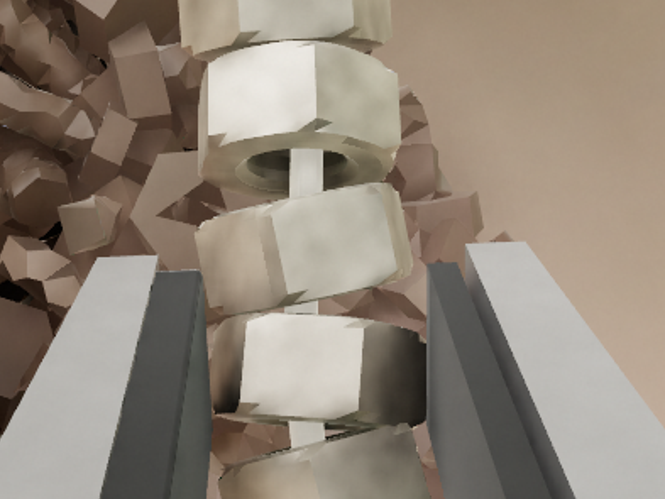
### How far into the scene is the spot at pixel 344,408, counting from the camera?
About 3.0 inches

### depth of the spot at pixel 625,264
About 6.5 inches

### depth from camera for the spot at pixel 68,149
About 5.4 inches

